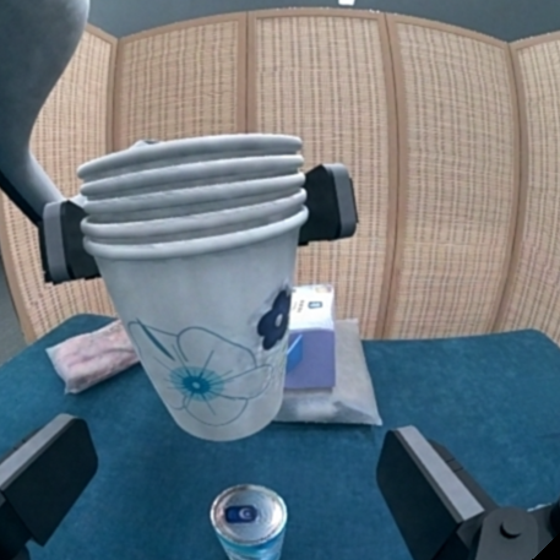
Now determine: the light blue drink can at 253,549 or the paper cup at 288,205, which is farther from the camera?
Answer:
the light blue drink can
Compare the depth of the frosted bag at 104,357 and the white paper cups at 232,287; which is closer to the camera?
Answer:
the white paper cups
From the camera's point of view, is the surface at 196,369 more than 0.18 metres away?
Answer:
no
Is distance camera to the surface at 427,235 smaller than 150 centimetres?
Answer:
yes
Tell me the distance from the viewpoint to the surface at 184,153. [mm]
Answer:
approximately 49 millimetres
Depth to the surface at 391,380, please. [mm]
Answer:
approximately 491 millimetres
